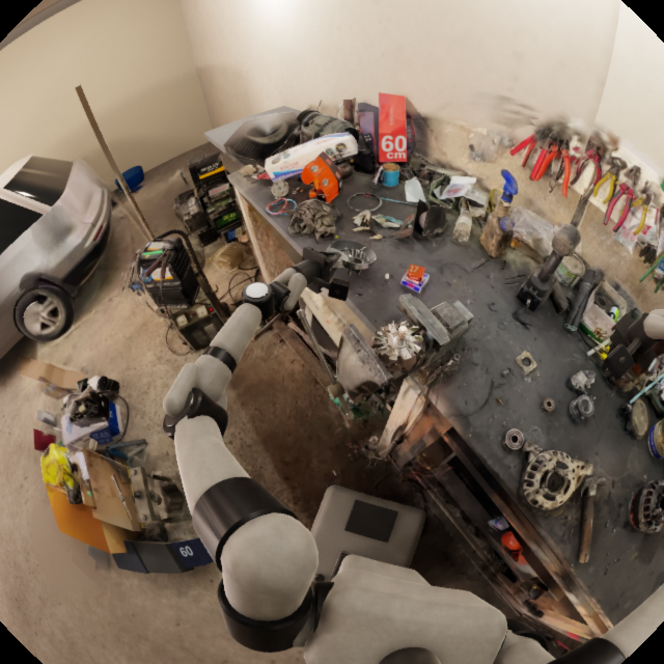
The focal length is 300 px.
- the alternator rotor at (x=387, y=342) depth estimate: 52.4 cm.
- the point at (x=370, y=517) depth estimate: 113.5 cm.
- the alternator housing at (x=530, y=448) depth estimate: 50.1 cm.
- the point at (x=366, y=564) depth estimate: 44.1 cm.
